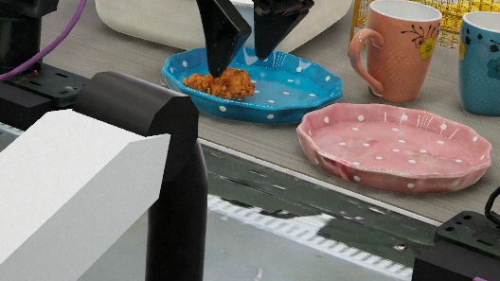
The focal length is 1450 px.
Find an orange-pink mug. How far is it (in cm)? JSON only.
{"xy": [399, 61], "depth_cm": 160.5}
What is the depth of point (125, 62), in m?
1.640
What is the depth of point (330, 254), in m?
1.238
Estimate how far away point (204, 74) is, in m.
1.617
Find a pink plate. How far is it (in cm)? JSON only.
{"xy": [457, 152], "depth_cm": 148.7}
